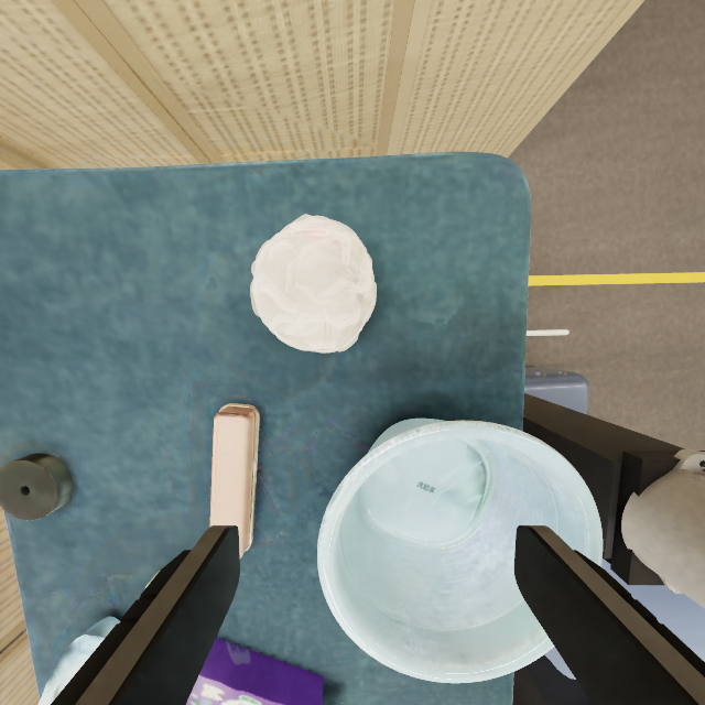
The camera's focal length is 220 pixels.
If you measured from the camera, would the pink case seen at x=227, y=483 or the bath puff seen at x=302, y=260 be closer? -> the bath puff
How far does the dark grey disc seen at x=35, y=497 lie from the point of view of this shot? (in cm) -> approx. 27.4 centimetres
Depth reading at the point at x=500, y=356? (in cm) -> approx. 27.2 centimetres
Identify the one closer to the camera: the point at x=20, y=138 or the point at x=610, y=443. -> the point at x=610, y=443
